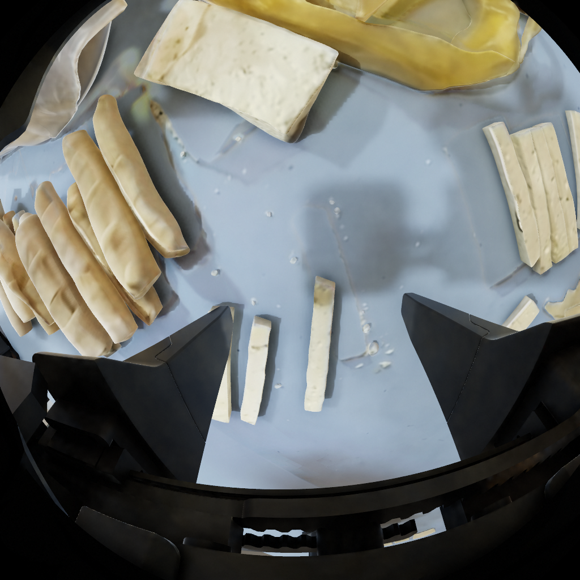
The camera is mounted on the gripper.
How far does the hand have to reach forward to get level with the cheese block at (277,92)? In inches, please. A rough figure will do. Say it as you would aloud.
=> One inch
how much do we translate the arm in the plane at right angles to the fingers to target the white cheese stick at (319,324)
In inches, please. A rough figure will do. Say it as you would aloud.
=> Right by zero inches, then down by one inch
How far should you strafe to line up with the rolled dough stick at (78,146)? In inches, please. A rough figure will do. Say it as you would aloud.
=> Left by five inches
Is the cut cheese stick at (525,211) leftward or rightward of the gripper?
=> Right
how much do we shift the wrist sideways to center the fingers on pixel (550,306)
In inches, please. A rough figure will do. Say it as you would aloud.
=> Right by eight inches
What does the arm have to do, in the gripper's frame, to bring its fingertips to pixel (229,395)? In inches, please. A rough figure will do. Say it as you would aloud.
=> Left by two inches, then down by four inches, then forward by two inches
